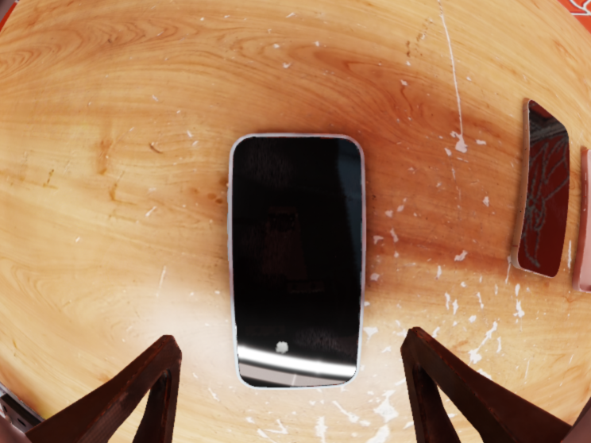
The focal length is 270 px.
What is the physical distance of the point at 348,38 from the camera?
0.155 m

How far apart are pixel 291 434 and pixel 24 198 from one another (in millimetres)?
283

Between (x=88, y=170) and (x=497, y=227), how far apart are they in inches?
11.64

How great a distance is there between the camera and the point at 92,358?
14.7cm

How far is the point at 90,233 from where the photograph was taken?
148mm

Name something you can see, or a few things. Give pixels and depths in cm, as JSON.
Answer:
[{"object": "black phone", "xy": [279, 230], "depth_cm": 14.2}]

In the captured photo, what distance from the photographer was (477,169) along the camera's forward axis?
0.521ft

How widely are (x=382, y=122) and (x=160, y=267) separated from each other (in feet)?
0.541

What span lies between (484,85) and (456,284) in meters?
0.158

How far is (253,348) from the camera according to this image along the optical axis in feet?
0.465

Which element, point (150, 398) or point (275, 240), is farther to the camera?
point (275, 240)

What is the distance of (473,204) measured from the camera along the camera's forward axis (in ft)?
0.520

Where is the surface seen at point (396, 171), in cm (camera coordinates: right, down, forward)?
(6.2, -3.1, 15.6)

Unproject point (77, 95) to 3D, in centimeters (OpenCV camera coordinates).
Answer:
(-17.1, -9.8, 14.7)

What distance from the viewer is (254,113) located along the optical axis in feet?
0.501

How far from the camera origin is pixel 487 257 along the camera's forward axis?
15.9cm

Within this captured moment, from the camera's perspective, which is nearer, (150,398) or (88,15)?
(150,398)
